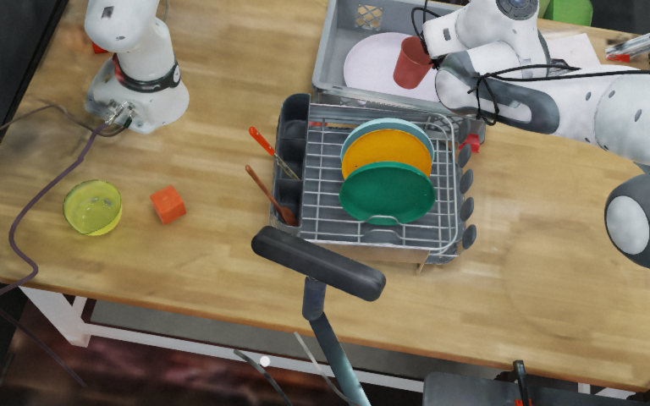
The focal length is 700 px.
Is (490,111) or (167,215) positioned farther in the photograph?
(167,215)

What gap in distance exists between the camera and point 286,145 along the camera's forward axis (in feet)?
4.570

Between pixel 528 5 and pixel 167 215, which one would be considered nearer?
pixel 528 5

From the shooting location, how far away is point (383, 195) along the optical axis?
53.58 inches

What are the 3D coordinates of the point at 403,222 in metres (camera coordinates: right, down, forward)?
(0.157, 0.038, 1.399)

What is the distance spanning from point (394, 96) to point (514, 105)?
1.715 ft

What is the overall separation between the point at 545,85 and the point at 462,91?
0.483 feet

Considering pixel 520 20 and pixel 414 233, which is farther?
pixel 414 233

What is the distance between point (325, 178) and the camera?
4.774 ft

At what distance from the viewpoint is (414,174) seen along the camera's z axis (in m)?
1.306

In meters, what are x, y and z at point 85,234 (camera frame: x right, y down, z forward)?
(-0.462, 0.061, 1.344)

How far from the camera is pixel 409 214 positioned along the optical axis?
1.397 metres

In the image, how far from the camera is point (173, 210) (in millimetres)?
1399

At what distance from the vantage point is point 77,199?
55.56 inches

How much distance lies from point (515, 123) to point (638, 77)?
176 millimetres

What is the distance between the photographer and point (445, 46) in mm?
1173

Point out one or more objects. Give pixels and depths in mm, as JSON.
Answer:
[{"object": "yellow green bowl", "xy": [88, 209], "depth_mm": 1432}, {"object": "orange block", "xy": [168, 211], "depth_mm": 1390}, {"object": "brown wooden spoon", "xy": [287, 213], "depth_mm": 1360}, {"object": "green plate", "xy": [365, 194], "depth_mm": 1360}, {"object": "red handled knife", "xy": [265, 145], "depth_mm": 1284}]

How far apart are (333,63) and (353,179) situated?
1.412 ft
